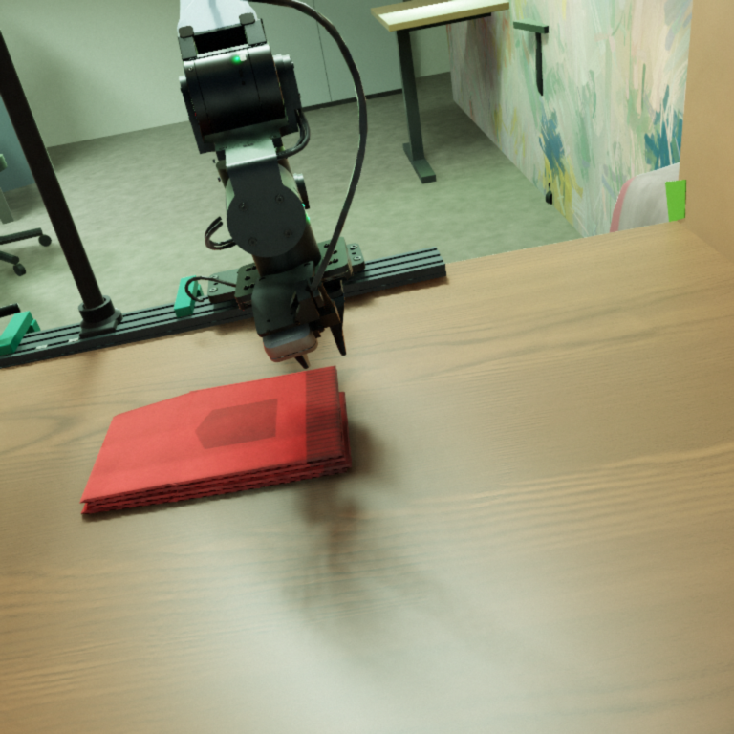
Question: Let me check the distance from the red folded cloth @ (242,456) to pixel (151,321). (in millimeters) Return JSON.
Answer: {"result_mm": 353}

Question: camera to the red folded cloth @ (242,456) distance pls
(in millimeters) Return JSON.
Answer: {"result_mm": 675}

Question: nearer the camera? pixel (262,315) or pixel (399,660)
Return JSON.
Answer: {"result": "pixel (399,660)"}

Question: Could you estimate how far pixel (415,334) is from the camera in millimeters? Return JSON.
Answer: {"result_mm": 850}

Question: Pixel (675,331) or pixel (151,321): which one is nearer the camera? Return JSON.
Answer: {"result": "pixel (675,331)"}

